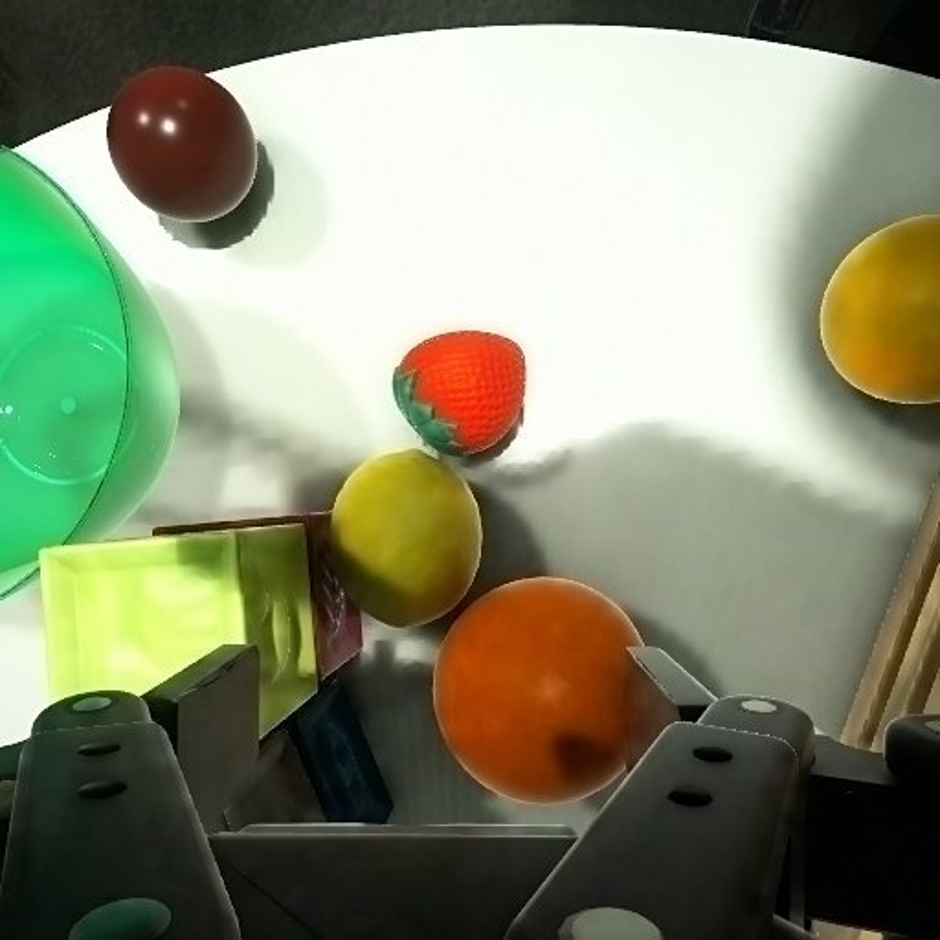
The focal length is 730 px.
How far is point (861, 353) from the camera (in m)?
0.233
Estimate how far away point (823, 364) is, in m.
0.271
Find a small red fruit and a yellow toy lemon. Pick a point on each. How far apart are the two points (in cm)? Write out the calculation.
Small red fruit: pixel (461, 379), depth ≈ 24.3 cm
Yellow toy lemon: pixel (414, 566), depth ≈ 23.2 cm
Offset in the image plane ≈ 6.3 cm
Depth offset = 24.3 − 23.2 = 1.1 cm
Distance = √(offset in the image plane² + depth offset²) = √(6.3² + 1.1²) = 6.4 cm
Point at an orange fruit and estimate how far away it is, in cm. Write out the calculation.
Location: (557, 738)
Edge pixels: (517, 800), (551, 578)
Span in the image = √((551 − 517)² + (800 − 578)²) = 225 px
True span ≈ 6.7 cm
Depth = focal length × true span ÷ span in the image = 730 × 6.7 ÷ 225 = 21.7 cm
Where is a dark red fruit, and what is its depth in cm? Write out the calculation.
Location: (201, 138)
Edge pixels: (106, 144), (256, 144)
Span in the image = 256 − 106 = 150 px
True span ≈ 5.1 cm
Depth = focal length × true span ÷ span in the image = 730 × 5.1 ÷ 150 = 24.8 cm
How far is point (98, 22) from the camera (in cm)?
110.9
